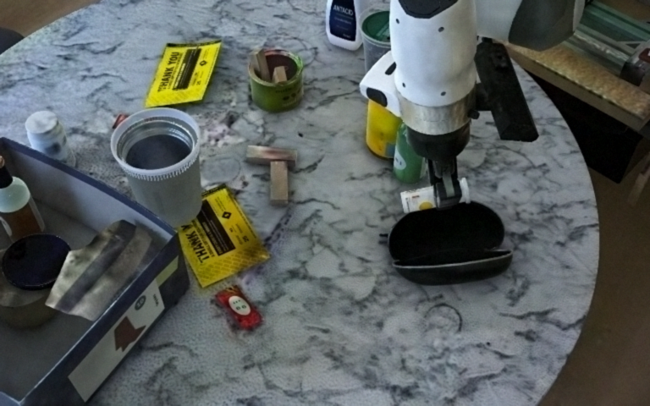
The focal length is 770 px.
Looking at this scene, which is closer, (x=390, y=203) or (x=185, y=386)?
(x=185, y=386)

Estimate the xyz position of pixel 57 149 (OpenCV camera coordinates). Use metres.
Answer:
(-0.389, -0.078, 1.119)

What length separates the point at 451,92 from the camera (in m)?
0.797

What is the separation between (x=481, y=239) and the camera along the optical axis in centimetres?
107.8

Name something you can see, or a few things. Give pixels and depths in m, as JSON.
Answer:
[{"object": "black glasses case", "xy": [427, 259], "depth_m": 1.055}, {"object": "white tube", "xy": [418, 195], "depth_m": 1.003}, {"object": "clear plastic tub", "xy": [173, 205], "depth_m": 1.037}, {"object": "yellow flat package", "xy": [195, 70], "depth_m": 1.283}, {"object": "wooden block", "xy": [271, 154], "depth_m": 1.171}, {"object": "dark lid", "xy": [32, 258], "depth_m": 0.987}]

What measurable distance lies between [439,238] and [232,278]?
0.965 ft

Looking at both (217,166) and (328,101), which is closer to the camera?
(217,166)

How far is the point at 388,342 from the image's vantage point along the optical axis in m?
0.987

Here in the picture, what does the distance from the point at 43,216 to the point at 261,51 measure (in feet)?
1.371

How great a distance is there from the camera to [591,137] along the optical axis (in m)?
1.931

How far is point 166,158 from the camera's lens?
3.566ft

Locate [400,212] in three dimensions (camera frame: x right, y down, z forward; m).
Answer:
(0.110, 0.014, 1.120)

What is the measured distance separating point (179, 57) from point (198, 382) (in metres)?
0.605

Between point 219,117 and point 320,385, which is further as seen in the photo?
point 219,117

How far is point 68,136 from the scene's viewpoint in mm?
1214

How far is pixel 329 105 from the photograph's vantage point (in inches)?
49.62

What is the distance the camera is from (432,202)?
100.2 centimetres

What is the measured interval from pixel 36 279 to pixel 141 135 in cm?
23.2
